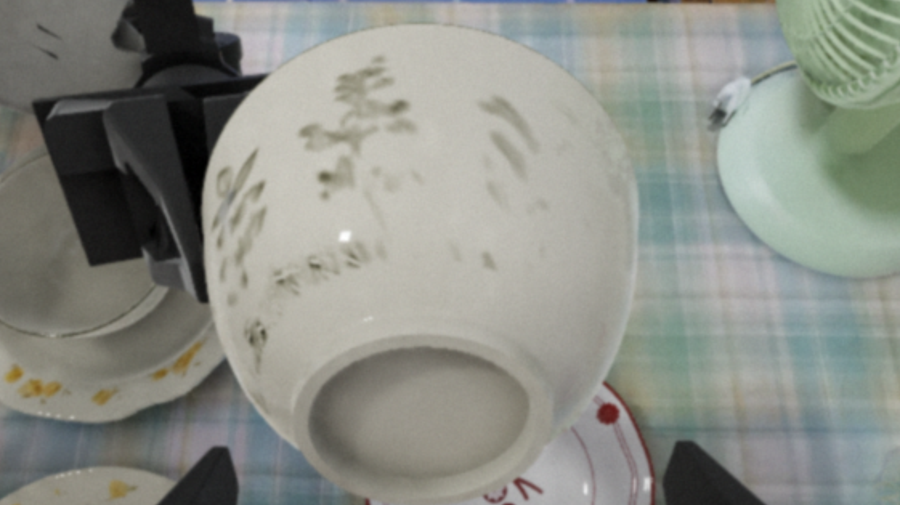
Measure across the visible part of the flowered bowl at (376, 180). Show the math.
Actual span: about 10.3 cm
Edge pixels: (205, 264), (636, 264)
Span in pixels = 636 - 205 = 431 px
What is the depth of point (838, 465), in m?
0.448
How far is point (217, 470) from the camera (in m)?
0.125
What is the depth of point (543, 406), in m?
0.138
